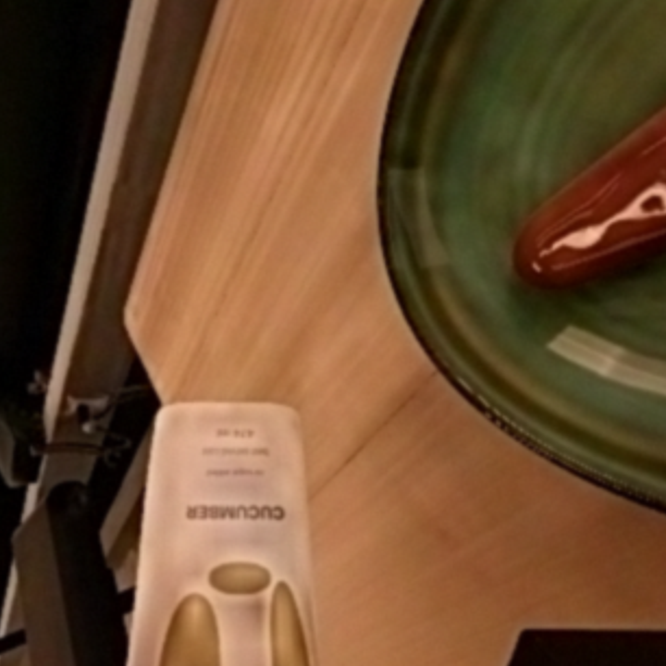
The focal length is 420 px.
farther of the point at <636, 199> and the point at <349, 358>: the point at <349, 358>
farther of the point at <529, 77> and the point at <349, 105>: the point at <349, 105>
farther of the point at <499, 434> and the point at <201, 636>: the point at <499, 434>
the point at <53, 645> depth value: 60 cm
the point at <499, 434> distance from the point at <636, 199>: 10 cm
distance the point at <201, 636> to the point at <529, 77>: 20 cm
